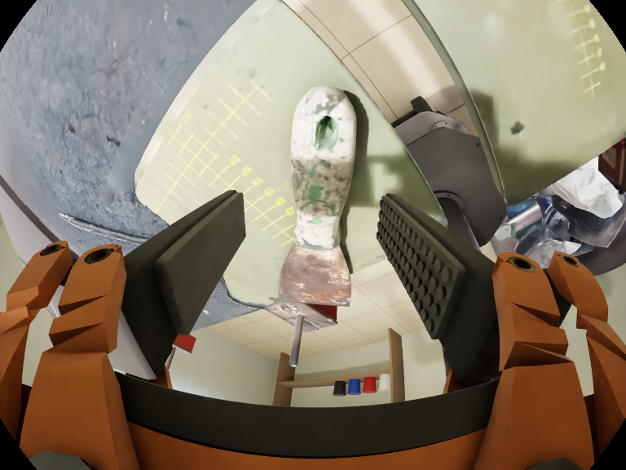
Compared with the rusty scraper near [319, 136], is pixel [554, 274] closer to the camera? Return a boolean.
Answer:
True
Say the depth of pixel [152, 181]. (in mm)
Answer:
156 millimeters.
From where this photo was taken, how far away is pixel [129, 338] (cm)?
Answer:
3.4 centimeters.
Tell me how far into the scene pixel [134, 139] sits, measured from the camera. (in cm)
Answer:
13.1 centimeters.
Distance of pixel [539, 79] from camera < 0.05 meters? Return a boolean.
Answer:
False
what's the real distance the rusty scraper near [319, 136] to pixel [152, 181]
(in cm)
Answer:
13.1 centimeters.
